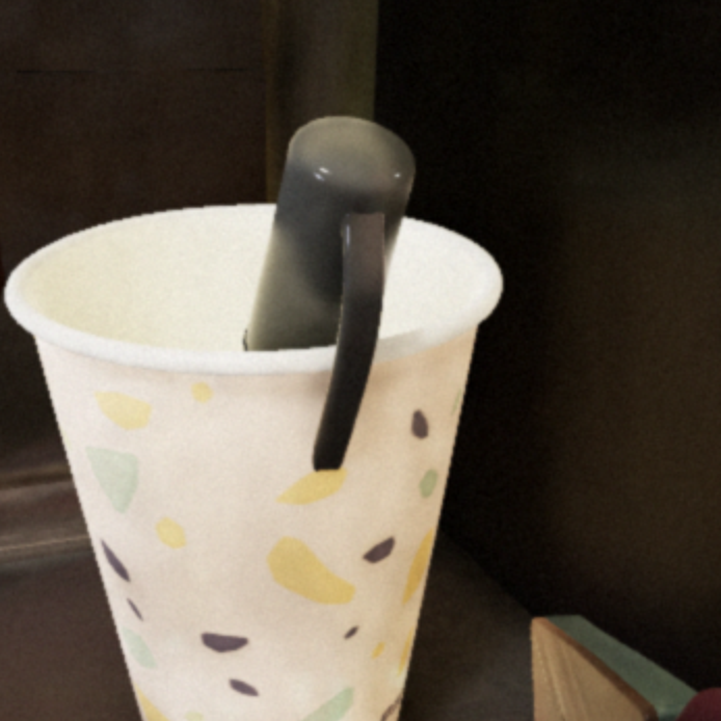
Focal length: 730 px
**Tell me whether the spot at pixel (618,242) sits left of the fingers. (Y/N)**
N

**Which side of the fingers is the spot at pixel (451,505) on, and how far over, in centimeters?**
5 centimeters to the right, roughly.

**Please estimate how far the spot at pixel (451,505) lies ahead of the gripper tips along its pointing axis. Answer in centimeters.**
About 9 centimeters.

